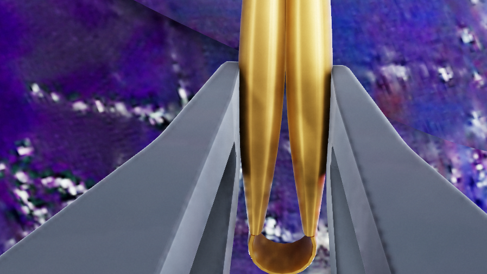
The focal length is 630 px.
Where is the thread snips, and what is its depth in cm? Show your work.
Location: (300, 43)
Opposite edges: (239, 44), (332, 44)
Span in pixels = 332 − 239 = 93 px
Physical span ≈ 1.6 cm
Distance = focal length × physical span / span in pixels = 630 × 1.6 / 93 = 10.8 cm
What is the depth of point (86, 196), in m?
0.07
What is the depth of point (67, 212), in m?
0.06
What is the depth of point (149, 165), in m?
0.07
